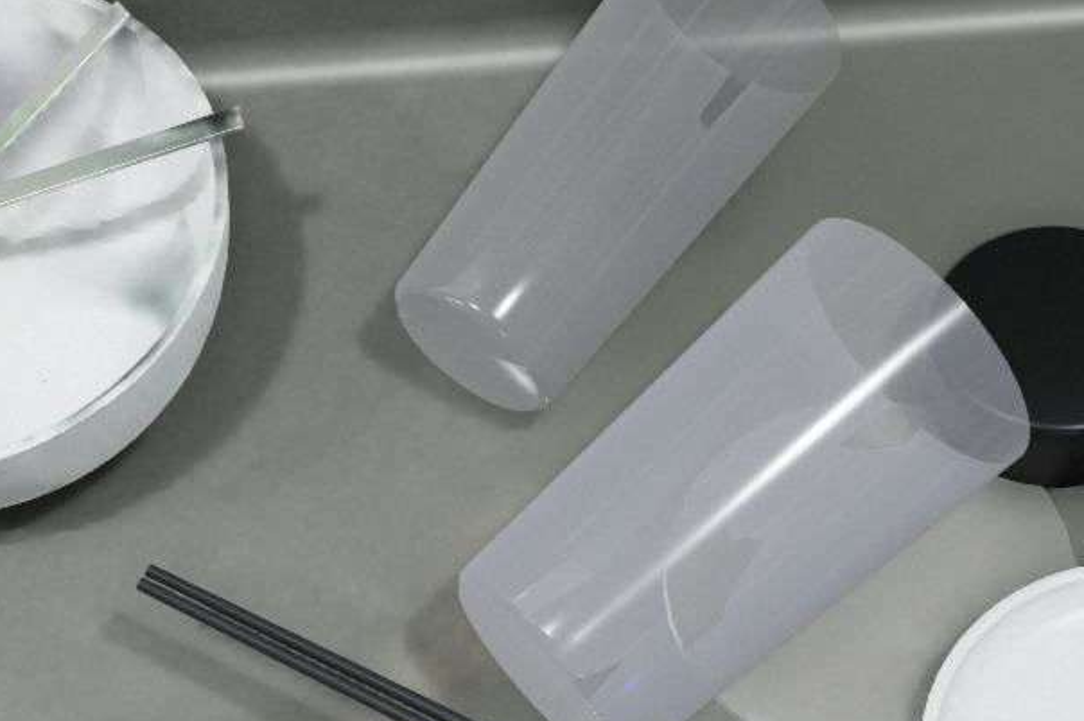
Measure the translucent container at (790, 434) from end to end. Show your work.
True size ≈ 14.9 cm
Endpoints: (531, 702), (961, 299)
Size in the image = √((961 - 531)² + (702 - 299)²) = 589 px
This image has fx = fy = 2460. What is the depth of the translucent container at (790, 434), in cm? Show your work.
Depth = focal length × true size / size in the image = 2460 × 14.9 / 589 = 62.2 cm
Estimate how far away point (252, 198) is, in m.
0.74
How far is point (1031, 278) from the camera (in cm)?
67.0
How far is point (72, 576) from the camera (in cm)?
69.5
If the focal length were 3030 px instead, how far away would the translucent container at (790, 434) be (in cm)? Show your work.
Depth = focal length × true size / size in the image = 3030 × 14.9 / 589 = 76.7 cm
